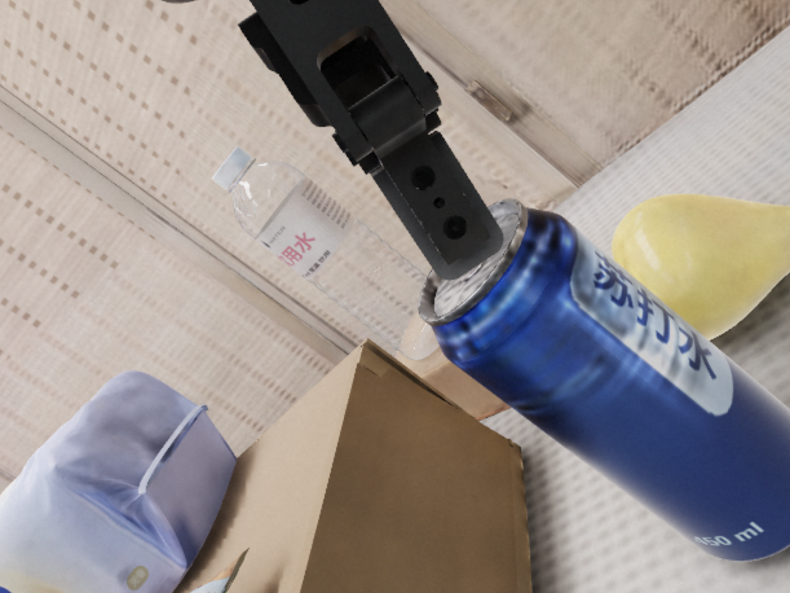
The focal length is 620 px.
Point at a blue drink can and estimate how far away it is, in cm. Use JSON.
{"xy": [675, 439], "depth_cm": 20.6}
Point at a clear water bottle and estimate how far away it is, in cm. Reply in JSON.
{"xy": [345, 241], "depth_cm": 44.3}
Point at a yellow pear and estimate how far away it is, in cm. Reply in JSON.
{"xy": [747, 254], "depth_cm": 28.9}
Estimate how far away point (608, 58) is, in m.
0.56
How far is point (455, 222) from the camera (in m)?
0.17
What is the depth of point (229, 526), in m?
0.35
